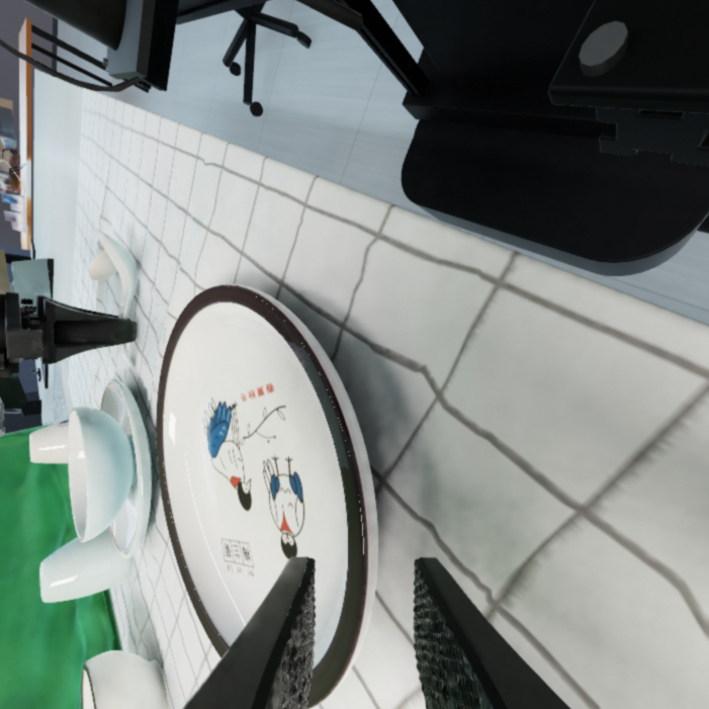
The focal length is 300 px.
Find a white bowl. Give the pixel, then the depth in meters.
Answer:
(125, 690), 0.258 meters

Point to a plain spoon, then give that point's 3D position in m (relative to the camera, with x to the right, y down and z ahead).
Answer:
(118, 252), at (-0.227, -0.099, 0.281)

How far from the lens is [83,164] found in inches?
19.98

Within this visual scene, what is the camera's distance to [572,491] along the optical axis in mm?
77

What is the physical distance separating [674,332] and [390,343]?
2.74 inches

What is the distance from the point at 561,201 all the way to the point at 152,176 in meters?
0.611

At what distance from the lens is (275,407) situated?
145mm

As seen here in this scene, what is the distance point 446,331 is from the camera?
0.096m

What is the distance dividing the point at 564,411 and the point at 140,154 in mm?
411

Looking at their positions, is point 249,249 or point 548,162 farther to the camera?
point 548,162

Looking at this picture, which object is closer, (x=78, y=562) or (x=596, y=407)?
(x=596, y=407)

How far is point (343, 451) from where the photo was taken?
96 millimetres

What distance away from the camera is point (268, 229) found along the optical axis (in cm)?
15.8

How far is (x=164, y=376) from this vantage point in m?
0.200

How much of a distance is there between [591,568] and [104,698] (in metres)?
0.388

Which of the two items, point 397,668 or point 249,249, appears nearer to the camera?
point 397,668

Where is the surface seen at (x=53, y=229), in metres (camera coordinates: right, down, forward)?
(-0.909, -0.379, 0.873)

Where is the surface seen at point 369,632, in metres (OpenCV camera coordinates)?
(0.005, 0.108, 0.121)

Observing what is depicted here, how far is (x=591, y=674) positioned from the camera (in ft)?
0.251

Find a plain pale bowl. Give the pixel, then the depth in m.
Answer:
(107, 472), 0.262 m
